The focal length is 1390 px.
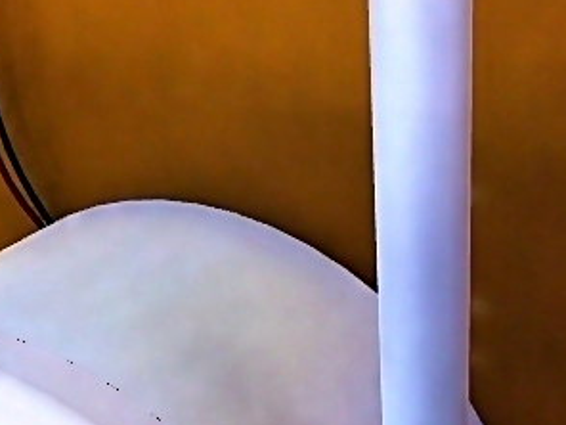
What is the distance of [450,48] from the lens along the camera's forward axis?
0.342 ft

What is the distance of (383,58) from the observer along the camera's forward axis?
104 mm

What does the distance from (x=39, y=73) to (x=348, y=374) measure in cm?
6.4

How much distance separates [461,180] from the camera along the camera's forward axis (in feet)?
0.365

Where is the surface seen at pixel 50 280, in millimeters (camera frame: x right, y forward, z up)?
(-27, 162, -8)

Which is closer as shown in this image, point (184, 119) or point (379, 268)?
point (379, 268)

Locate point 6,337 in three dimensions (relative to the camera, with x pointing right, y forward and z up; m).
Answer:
(-0.030, 0.148, -0.013)

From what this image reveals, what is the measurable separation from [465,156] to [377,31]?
14 mm

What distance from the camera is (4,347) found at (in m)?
0.146

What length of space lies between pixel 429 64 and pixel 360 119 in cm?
6.6

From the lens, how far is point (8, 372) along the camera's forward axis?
0.463 ft

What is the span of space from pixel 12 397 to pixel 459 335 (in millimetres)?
48

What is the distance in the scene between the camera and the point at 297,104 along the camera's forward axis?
17.3 cm

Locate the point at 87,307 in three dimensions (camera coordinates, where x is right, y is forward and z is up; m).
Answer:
(-0.022, 0.155, -0.011)

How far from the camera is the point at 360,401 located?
0.160m

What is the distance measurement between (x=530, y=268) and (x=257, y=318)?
0.033m

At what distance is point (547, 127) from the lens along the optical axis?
0.519 ft

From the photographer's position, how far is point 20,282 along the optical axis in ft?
0.531

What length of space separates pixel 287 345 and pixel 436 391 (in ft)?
0.140
